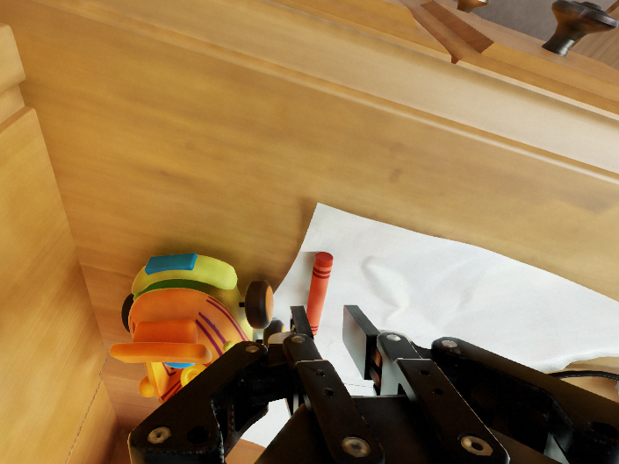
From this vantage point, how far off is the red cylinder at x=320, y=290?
177 mm
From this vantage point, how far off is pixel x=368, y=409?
86 mm
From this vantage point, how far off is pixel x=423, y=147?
135 mm
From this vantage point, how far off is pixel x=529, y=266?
175 mm
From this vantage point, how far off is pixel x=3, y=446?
118 mm
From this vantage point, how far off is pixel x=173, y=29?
106 mm
